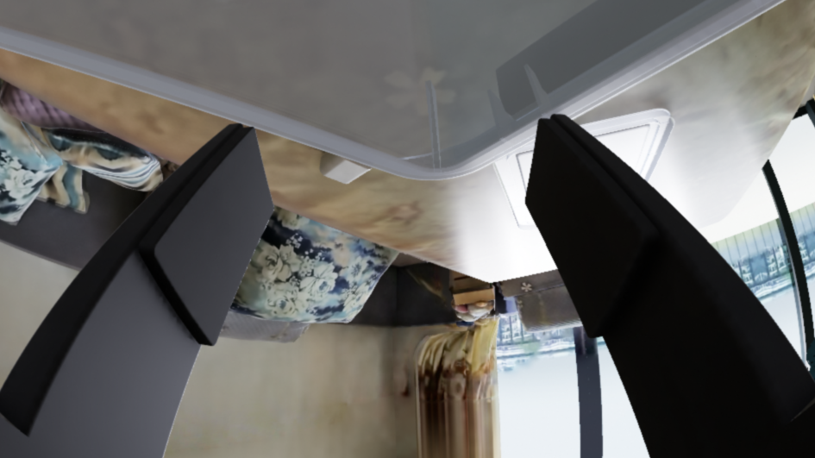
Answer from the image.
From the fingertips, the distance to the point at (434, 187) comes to 38.7 cm.
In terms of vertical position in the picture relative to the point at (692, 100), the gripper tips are further down.
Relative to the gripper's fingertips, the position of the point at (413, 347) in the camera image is lower.
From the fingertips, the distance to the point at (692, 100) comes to 39.8 cm.
